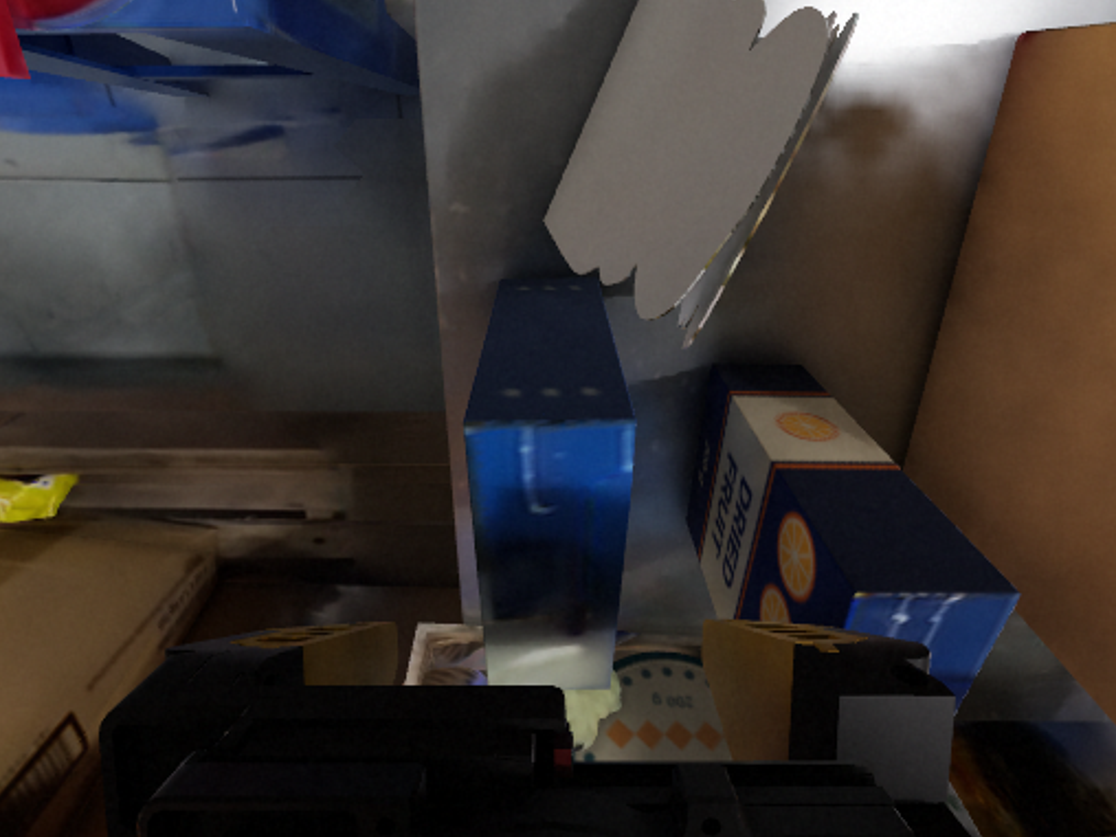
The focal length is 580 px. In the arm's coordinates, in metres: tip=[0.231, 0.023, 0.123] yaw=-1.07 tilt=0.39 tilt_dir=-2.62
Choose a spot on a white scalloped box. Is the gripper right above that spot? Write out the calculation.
White scalloped box: at (719, 88)
Spot straight below the gripper: (551, 584)
Error right in the image: about 0.050 m
Error up in the image: about 0.145 m
Image right, in the arm's axes = (cos(yaw), sin(yaw)) = (cos(-1.07), sin(-1.07)) = (0.480, -0.877)
Image up, in the arm's axes = (-sin(yaw), cos(yaw)) = (0.877, 0.480)
Move = error right * image right + error up * image up = 0.050 * (0.480, -0.877) + 0.145 * (0.877, 0.480) = (0.151, 0.026) m
New position = tip + move = (0.231, 0.023) + (0.151, 0.026) = (0.382, 0.049) m
Length of the move = sqrt(0.151^2 + 0.026^2) = 0.153 m
Lined up (within 0.02 m)? 0.153 >= 0.02, so no
